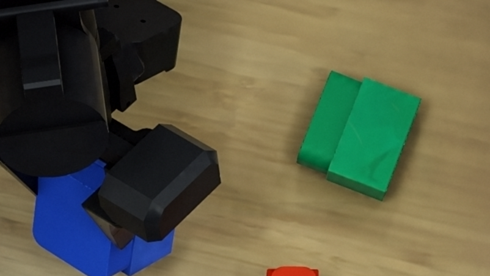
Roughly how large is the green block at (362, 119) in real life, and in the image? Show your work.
Real size ≈ 6.7 cm
Endpoints: (337, 184), (377, 81)
Size in pixels = sqrt((377 - 337)^2 + (184 - 81)^2) = 110 px
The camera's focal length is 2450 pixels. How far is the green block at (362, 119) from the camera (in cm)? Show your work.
Distance from the camera = focal length * real size / size in pixels = 2450 * 6.7 / 110 = 149.2 cm
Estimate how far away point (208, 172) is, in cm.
134.4
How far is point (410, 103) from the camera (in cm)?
150.4
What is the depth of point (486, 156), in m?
1.533
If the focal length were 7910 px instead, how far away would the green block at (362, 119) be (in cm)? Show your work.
Distance from the camera = focal length * real size / size in pixels = 7910 * 6.7 / 110 = 481.8 cm
